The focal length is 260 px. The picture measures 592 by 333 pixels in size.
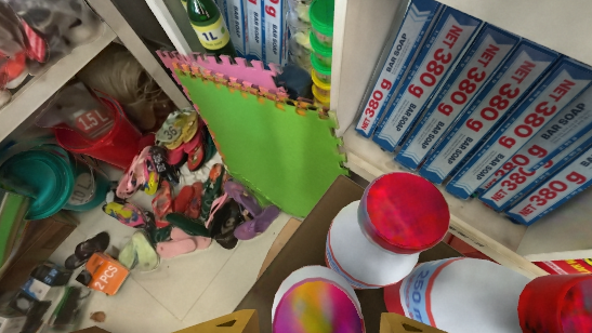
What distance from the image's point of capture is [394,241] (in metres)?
0.075

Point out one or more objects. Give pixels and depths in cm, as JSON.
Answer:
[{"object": "bleach bottle", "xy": [310, 315], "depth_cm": 6.9}, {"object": "soap bar", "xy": [379, 96], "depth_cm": 64.4}, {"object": "green foam mat", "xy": [289, 168], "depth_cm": 87.6}]

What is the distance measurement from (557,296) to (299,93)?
2.172ft

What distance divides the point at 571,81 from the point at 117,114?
138.9cm

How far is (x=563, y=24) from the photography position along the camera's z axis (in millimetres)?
213

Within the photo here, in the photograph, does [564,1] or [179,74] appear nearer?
[564,1]

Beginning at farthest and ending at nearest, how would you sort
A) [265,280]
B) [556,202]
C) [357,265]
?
[556,202] → [265,280] → [357,265]

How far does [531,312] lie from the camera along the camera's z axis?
0.065 meters

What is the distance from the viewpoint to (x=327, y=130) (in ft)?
2.010

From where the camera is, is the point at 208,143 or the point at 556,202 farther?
the point at 208,143

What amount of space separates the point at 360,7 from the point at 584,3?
26.2cm

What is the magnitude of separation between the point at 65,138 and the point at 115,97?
0.268 metres

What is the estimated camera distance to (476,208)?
619 mm

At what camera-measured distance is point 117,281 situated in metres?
1.105

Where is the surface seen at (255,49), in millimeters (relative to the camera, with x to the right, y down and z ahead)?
(-112, -341, 823)

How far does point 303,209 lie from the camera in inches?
41.41

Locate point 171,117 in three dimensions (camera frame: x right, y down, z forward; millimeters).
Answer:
(-591, -225, 1334)

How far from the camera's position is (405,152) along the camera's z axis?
65.9cm
